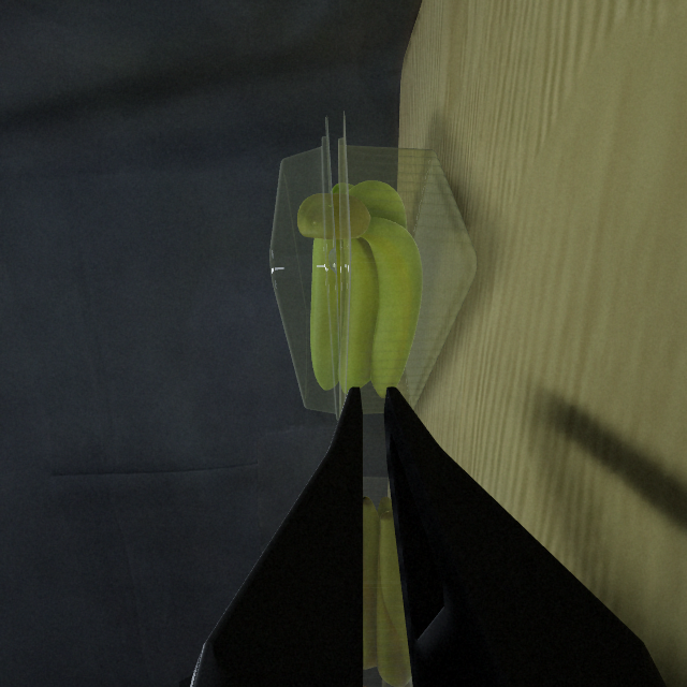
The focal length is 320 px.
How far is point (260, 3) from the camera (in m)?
0.234
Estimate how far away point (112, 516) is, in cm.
48.4
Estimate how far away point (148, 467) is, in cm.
46.3
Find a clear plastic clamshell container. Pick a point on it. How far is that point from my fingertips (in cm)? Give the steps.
Where the fingertips would meet: pixel (372, 399), depth ≈ 11.1 cm
Clear plastic clamshell container: pixel (398, 208), depth ≈ 16.7 cm
Forward = object depth - fingertip depth = 16.7 - 11.1 = 5.6 cm
Right of the fingertips ≈ 1.9 cm
Down from the fingertips ≈ -9.0 cm
Total distance = √(forward² + right² + down²) = √(5.6² + 1.9² + (-9.0)²) = 10.8 cm
